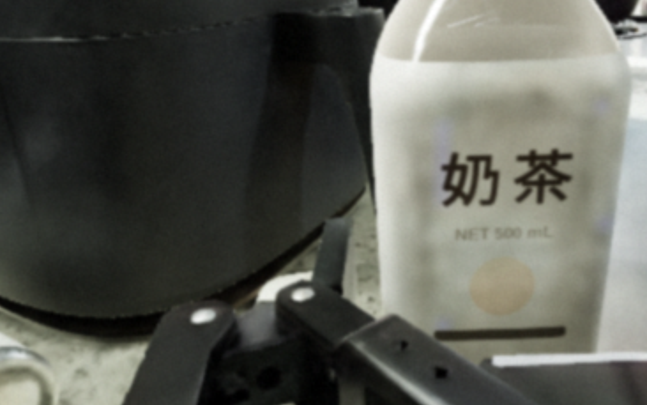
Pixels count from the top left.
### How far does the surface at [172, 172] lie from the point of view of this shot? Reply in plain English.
Its depth is about 27.6cm.

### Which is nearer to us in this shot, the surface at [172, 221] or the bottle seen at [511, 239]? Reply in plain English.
That's the bottle seen at [511, 239].

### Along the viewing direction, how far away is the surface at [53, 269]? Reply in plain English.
Somewhere near 29.5cm.

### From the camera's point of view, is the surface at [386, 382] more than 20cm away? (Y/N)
N

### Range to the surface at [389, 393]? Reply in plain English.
Approximately 8.4cm.

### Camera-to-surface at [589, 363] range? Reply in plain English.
Depth: 9.1cm.

